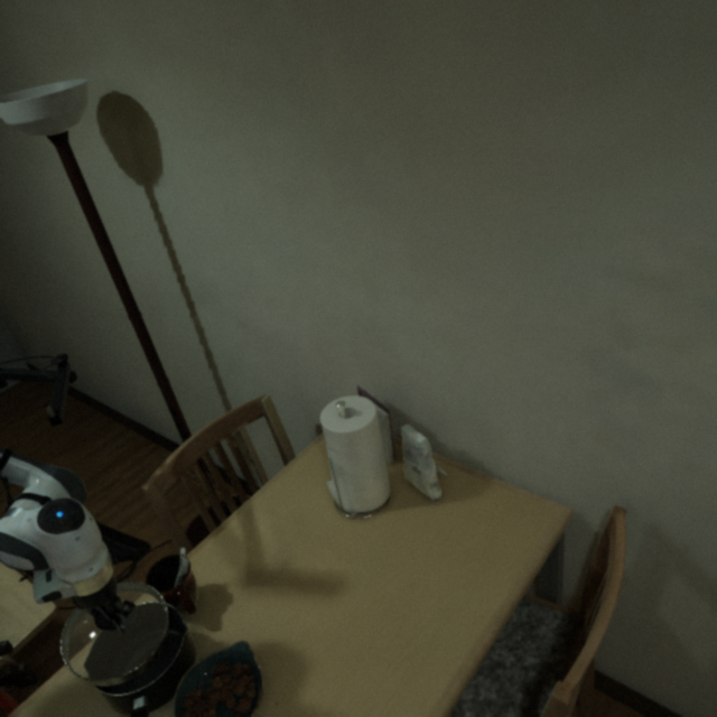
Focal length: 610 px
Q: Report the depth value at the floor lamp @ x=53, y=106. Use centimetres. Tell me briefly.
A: The floor lamp @ x=53, y=106 sits about 155 cm away.
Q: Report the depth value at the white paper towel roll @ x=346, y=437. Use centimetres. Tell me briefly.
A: The white paper towel roll @ x=346, y=437 sits about 143 cm away.
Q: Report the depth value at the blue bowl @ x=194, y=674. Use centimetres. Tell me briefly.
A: The blue bowl @ x=194, y=674 sits about 127 cm away.
